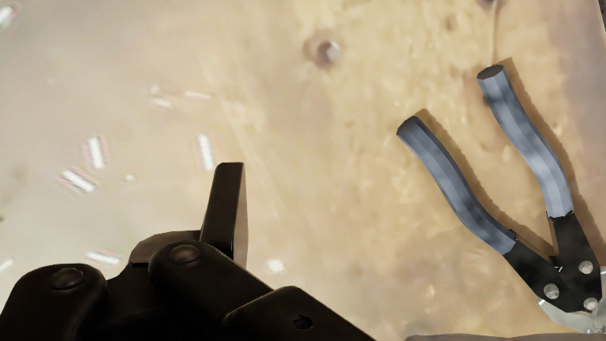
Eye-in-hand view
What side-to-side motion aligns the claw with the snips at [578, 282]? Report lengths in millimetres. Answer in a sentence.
The side offset from the fingertips to the snips at [578, 282] works out to 157 mm right.
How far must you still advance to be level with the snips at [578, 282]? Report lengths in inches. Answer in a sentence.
The approach-axis offset between the TCP and the snips at [578, 282] is 9.0 in.
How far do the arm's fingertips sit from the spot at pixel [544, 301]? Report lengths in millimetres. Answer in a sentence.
The Euclidean distance from the gripper fingertips to the spot at pixel [544, 301] is 346 mm.
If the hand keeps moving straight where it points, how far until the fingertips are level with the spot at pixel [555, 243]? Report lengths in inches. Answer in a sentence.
Depth-wise, along the approach, the spot at pixel [555, 243] lies in front of the fingers by 9.2 in.
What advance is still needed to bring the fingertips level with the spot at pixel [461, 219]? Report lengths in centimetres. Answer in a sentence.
In the gripper's forward direction, the gap from the tips to the spot at pixel [461, 219] measures 23.3 cm.
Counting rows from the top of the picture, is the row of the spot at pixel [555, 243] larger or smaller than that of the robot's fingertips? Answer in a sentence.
The row number is larger for the spot at pixel [555, 243].
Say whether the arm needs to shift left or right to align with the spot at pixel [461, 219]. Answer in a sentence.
Horizontally, the spot at pixel [461, 219] is offset from the gripper to the right.
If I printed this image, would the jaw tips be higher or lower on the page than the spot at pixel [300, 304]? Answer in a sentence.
In the image, the jaw tips appear higher than the spot at pixel [300, 304].
